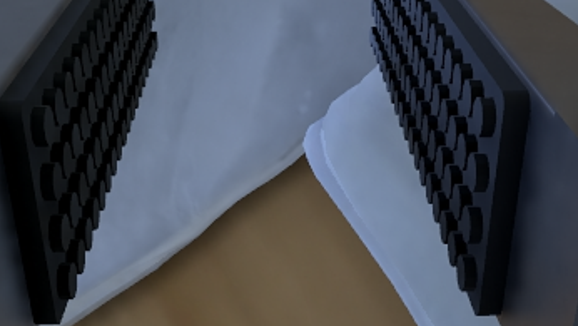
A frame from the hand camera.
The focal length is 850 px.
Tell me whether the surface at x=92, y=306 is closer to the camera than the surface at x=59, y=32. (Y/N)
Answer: N
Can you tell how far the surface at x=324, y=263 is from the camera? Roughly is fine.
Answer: about 29 cm
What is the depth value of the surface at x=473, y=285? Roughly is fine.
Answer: about 7 cm
